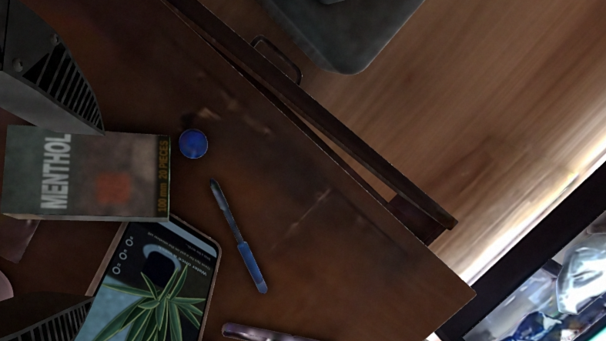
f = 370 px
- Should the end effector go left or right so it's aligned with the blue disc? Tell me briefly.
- Right.
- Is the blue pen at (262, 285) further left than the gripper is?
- No
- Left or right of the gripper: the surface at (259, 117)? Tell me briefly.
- Right, that's it.
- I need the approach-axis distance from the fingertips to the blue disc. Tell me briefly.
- About 8.2 centimetres along the axis.
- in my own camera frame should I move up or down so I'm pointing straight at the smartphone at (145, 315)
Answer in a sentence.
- Nudge it down.
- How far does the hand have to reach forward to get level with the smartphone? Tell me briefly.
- 5.3 centimetres forward.
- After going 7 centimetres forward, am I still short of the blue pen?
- Yes
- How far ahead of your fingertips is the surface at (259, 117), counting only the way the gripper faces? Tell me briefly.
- About 9.7 centimetres, forward only.
